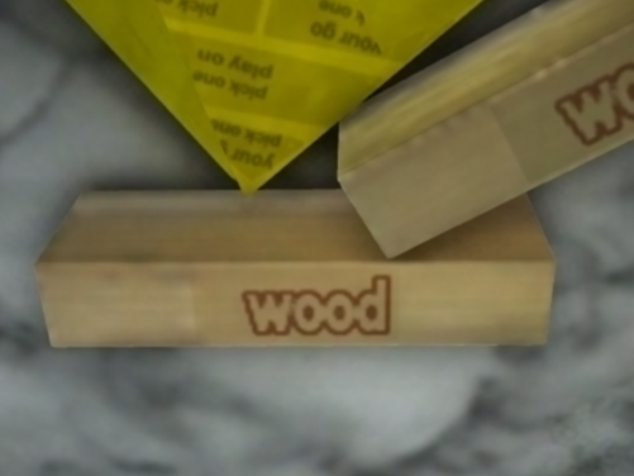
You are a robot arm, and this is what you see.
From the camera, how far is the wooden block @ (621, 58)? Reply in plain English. The wooden block @ (621, 58) sits about 0.104 m away.
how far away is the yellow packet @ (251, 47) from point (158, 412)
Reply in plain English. approx 0.078 m
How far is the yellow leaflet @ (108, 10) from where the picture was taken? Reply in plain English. About 0.122 m.
